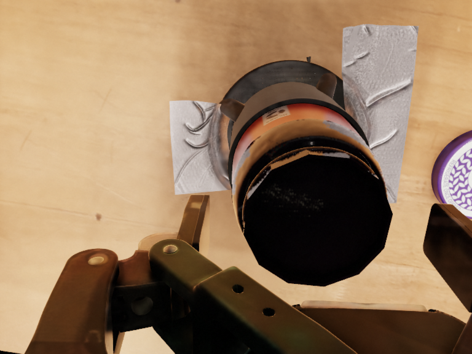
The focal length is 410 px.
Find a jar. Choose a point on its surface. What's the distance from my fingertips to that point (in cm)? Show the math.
Where the fingertips would meet: pixel (311, 206), depth ≈ 17.2 cm
Jar: pixel (282, 176), depth ≈ 16.8 cm
Ahead = object depth - fingertip depth = 16.8 - 17.2 = -0.4 cm
Right of the fingertips ≈ -1.2 cm
Down from the fingertips ≈ -1.2 cm
Distance = √(ahead² + right² + down²) = √((-0.4)² + (-1.2)² + (-1.2)²) = 1.7 cm
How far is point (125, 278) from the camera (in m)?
0.110
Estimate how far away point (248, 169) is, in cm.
17.7
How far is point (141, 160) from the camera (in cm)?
30.2
